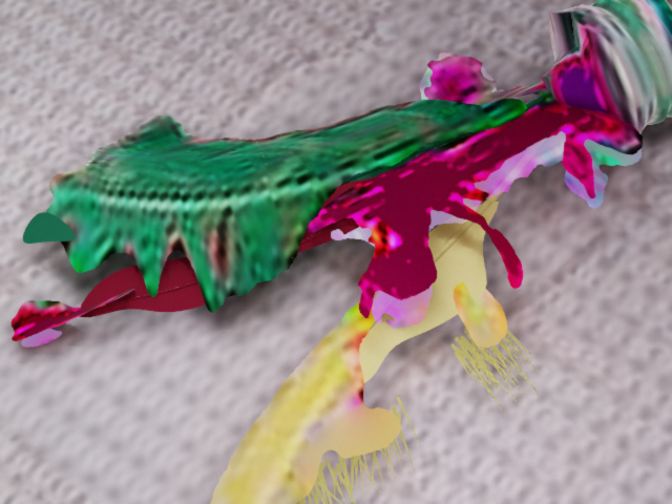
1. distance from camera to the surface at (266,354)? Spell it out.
sixty-eight centimetres
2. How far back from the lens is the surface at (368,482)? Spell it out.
sixty-five centimetres
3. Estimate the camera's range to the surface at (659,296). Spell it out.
sixty-nine centimetres
